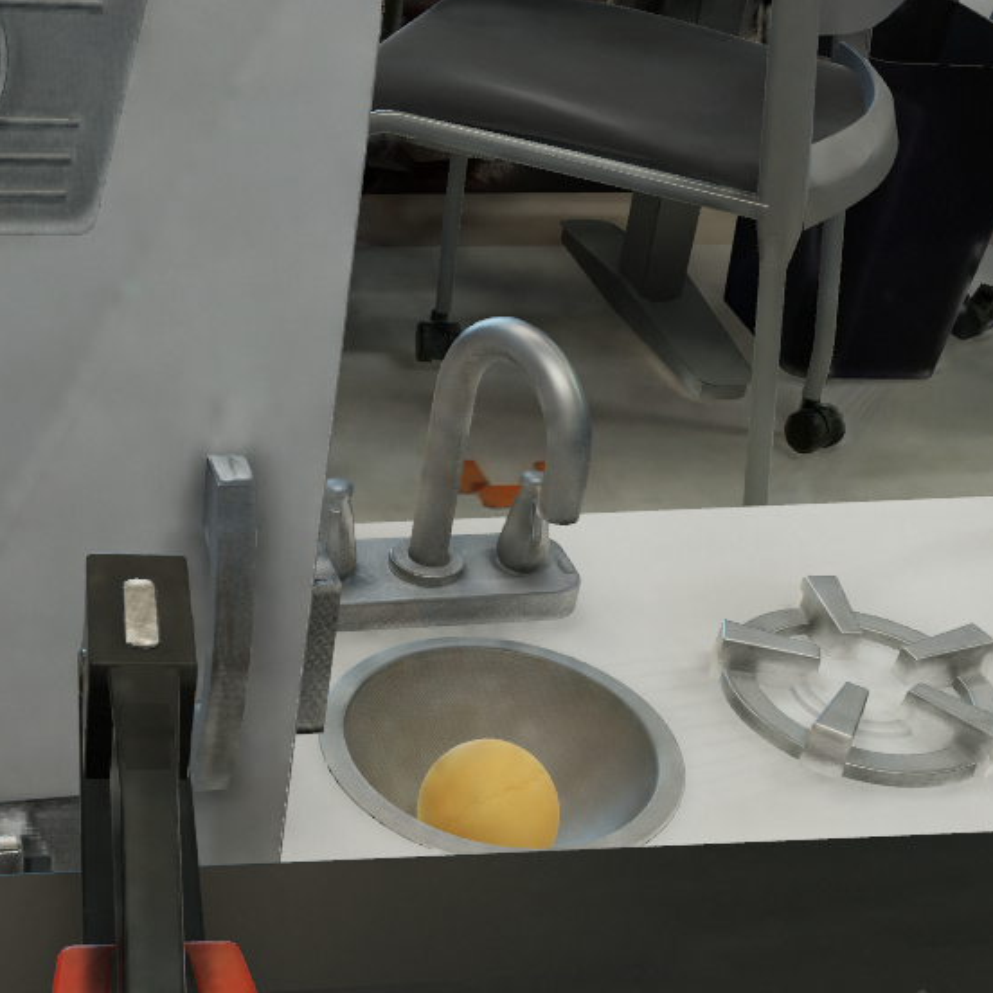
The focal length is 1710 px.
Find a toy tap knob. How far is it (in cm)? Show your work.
Location: (518, 535)
Edge pixels: (522, 473), (522, 573)
Apparent size = 573 − 473 = 100 px
Real size ≈ 5.1 cm
Distance from the camera = focal length × real size / apparent size = 1710 × 5.1 / 100 = 87.2 cm
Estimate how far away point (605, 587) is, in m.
0.882
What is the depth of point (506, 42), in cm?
165.6
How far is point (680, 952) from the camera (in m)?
0.287
